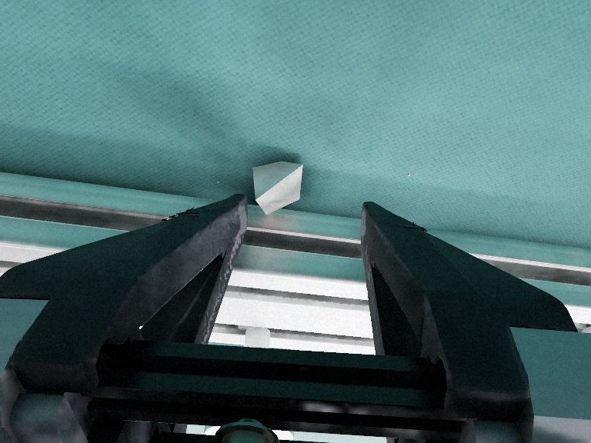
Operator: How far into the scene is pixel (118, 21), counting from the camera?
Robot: Roughly 13 cm.
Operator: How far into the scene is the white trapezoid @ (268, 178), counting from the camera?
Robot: Roughly 16 cm.
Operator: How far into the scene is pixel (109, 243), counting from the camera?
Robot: Roughly 11 cm.
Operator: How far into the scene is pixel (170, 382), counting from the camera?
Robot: Roughly 8 cm.
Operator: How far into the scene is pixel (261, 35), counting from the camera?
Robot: Roughly 13 cm.
